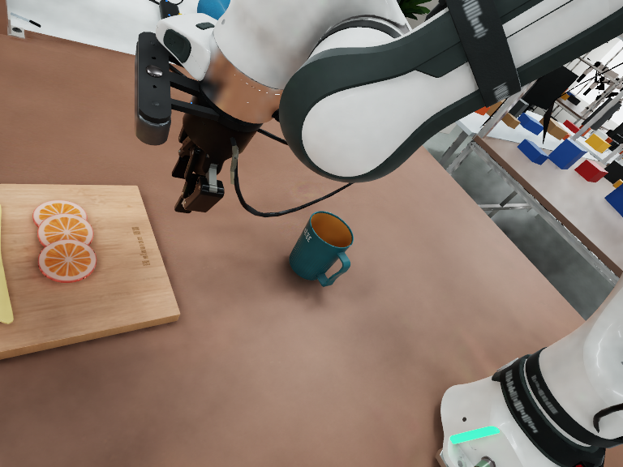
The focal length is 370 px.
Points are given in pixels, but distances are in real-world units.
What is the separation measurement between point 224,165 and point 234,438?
0.500 metres

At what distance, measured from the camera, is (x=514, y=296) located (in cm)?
92.2

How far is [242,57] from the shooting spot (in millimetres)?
309

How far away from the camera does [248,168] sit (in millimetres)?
770

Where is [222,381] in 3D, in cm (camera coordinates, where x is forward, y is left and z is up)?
(44.6, 10.8, -18.1)

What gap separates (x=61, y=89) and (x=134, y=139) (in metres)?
0.163

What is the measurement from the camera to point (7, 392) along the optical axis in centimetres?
34.7

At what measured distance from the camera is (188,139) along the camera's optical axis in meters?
0.441

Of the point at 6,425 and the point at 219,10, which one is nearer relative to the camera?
the point at 6,425

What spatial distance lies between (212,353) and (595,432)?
1.465ft

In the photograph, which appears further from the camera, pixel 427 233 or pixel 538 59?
pixel 427 233

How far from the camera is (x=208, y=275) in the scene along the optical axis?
54.2cm

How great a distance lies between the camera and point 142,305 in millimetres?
446

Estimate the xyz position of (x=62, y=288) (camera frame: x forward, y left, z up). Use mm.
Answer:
(416, 284, -62)

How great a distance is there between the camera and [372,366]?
567mm

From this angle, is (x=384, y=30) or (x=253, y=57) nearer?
(x=384, y=30)

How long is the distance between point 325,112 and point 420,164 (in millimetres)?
1076
